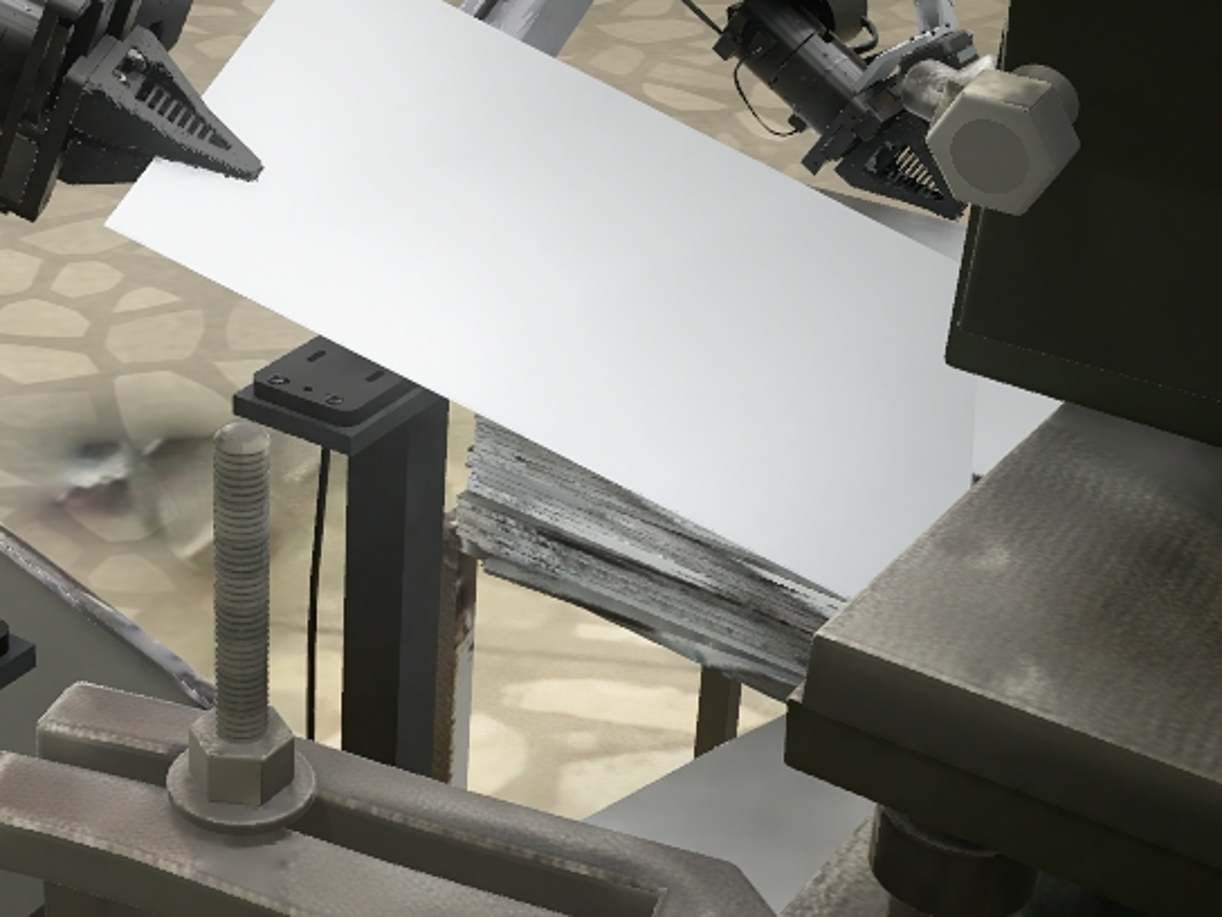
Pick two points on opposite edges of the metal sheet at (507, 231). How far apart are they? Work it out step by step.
Physical size ≈ 36.8 cm
Endpoints: (213, 83), (972, 465)
Size in pixels = √((972 − 213)² + (465 − 83)²) = 850 px
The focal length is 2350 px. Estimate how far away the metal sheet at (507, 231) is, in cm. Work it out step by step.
Depth = focal length × physical size / size in pixels = 2350 × 36.8 / 850 = 101.7 cm
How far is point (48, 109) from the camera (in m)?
0.95
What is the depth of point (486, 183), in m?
1.04
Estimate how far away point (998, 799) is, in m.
0.54
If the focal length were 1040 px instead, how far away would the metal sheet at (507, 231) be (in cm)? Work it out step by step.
Depth = focal length × physical size / size in pixels = 1040 × 36.8 / 850 = 45.0 cm
